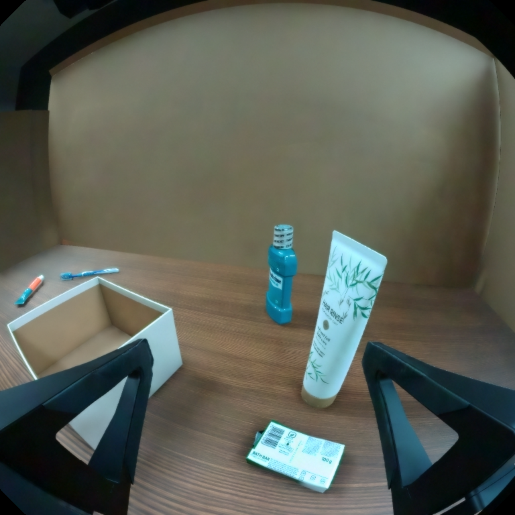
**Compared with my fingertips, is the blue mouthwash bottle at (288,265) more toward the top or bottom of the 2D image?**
top

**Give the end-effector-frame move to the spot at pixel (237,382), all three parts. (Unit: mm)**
33 left, 191 down, 144 forward

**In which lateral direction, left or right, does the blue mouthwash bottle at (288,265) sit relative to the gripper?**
right

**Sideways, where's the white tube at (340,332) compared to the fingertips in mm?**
72 right

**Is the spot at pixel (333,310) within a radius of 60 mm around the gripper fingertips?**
no

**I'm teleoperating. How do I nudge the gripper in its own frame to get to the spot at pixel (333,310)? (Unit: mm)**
66 right, 48 down, 110 forward

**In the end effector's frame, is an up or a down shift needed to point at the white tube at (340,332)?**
down

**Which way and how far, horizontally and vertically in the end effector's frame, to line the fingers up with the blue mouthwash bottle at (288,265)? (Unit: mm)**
40 right, 69 down

